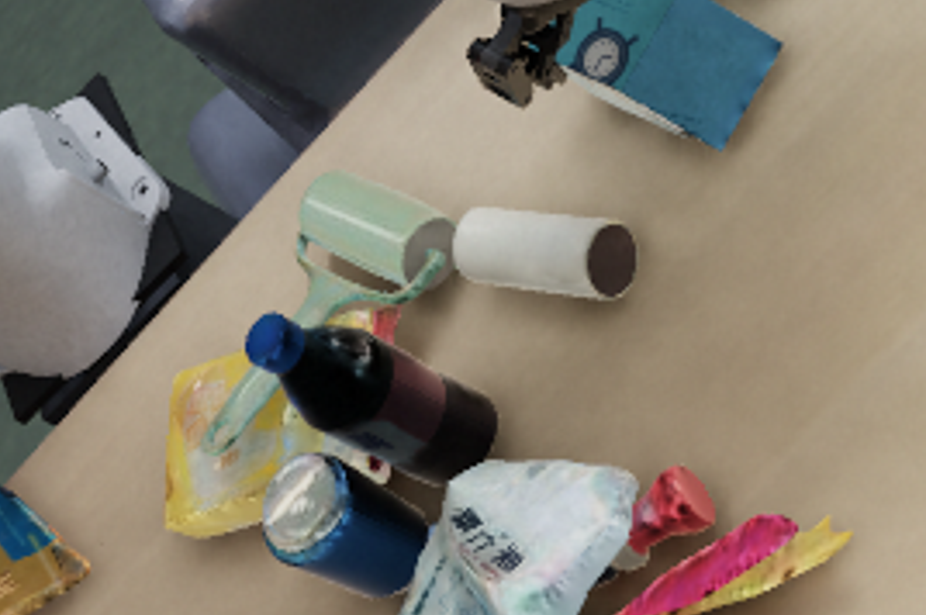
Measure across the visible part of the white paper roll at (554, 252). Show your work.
Actual size ≈ 10.7 cm
Edges: (452, 239), (638, 264)
Size in the image = √((638 - 452)² + (264 - 239)²) = 188 px
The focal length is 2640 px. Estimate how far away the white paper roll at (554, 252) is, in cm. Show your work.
Distance = focal length × actual size / size in the image = 2640 × 10.7 / 188 = 150.3 cm
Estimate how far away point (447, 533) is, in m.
1.42
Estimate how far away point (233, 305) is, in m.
1.70
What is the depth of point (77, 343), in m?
1.76
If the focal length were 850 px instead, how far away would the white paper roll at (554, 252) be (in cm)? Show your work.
Distance = focal length × actual size / size in the image = 850 × 10.7 / 188 = 48.4 cm
